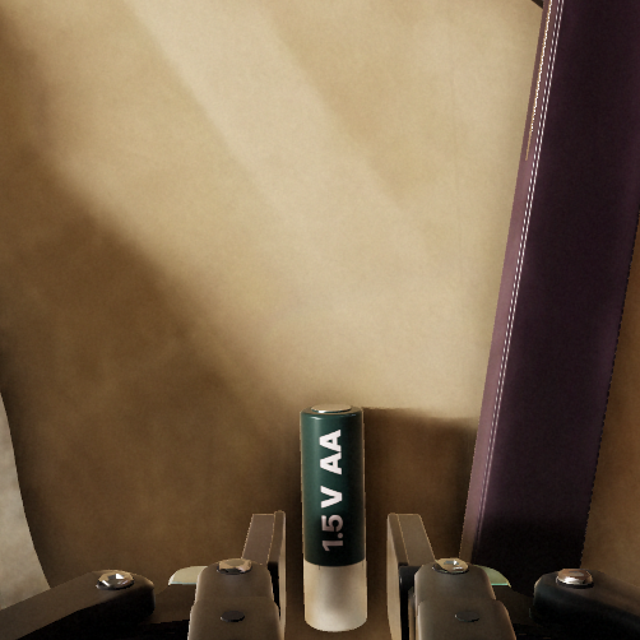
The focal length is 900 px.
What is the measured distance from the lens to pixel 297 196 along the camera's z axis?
205mm

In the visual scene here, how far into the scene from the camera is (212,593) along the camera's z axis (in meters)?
0.135

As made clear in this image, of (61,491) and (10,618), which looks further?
(61,491)

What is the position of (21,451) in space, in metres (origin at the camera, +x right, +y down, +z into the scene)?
(-0.065, 0.029, 0.197)

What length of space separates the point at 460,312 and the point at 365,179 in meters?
0.039

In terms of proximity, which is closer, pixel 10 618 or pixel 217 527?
pixel 10 618

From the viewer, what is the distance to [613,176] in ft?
0.649

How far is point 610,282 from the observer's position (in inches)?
7.92

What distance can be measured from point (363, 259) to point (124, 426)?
0.066m

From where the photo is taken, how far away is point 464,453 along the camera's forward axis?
217 millimetres

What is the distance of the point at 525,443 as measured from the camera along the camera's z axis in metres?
0.203

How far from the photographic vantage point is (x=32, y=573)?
6.81 inches

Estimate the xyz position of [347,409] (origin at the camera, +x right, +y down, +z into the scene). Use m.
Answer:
(0.006, 0.020, 0.199)

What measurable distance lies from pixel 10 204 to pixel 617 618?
143mm

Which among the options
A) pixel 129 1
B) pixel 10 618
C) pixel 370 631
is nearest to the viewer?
pixel 10 618

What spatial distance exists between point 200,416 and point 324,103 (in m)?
0.076

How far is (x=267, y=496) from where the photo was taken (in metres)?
0.208
